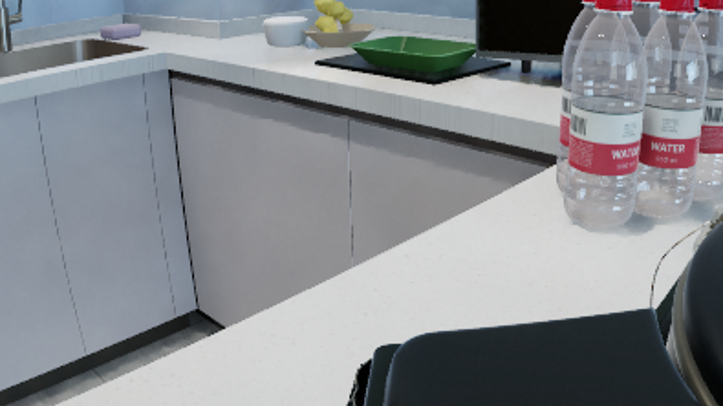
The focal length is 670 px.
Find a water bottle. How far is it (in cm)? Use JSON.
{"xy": [612, 165], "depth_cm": 52.5}
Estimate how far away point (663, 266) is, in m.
0.480
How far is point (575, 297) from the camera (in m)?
0.443
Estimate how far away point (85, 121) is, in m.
1.394
